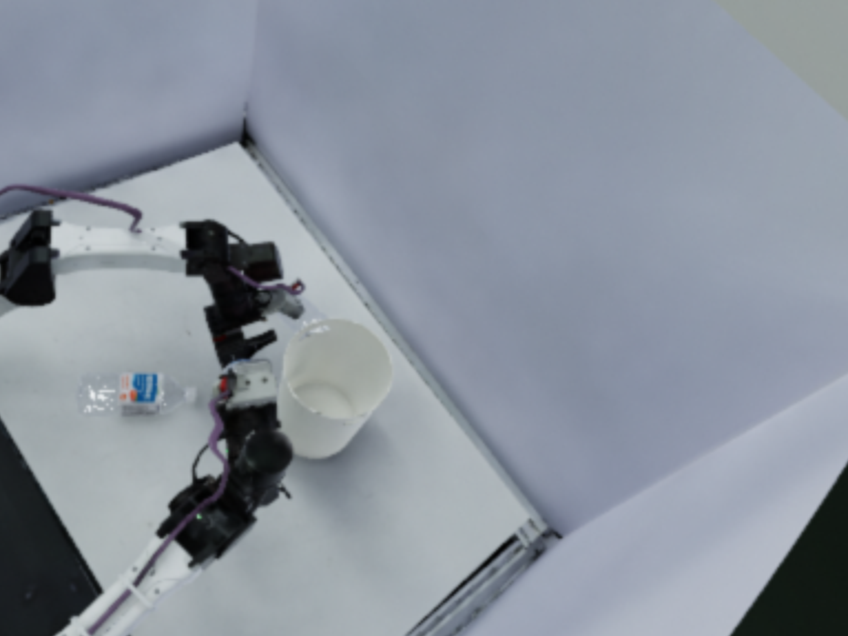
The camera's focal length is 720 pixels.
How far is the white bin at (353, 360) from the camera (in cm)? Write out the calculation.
Actual size ≈ 18.9 cm
Edge pixels: (285, 350), (367, 420)
Apparent size = √((367 − 285)² + (420 − 350)²) = 108 px
Distance from the camera = focal length × actual size / apparent size = 720 × 18.9 / 108 = 126.0 cm
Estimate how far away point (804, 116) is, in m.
0.764
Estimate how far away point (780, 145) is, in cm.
79.6
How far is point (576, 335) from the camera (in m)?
1.185
